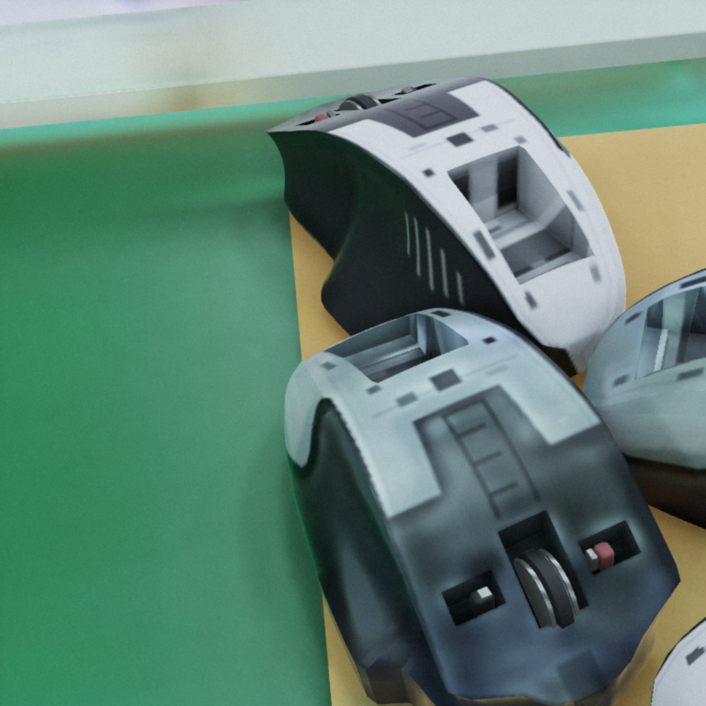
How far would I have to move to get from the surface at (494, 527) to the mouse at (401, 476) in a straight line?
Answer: 2.2 cm.
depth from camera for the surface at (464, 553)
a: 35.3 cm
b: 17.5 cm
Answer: a
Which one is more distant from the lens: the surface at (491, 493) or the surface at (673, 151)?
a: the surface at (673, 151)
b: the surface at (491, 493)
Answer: a
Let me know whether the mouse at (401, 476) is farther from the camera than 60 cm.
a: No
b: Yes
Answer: a
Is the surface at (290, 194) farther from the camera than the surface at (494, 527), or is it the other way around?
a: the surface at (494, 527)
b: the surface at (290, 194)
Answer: b
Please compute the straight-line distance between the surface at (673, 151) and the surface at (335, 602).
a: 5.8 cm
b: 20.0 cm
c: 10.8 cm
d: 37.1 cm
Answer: b
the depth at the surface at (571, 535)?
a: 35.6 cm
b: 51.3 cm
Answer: a
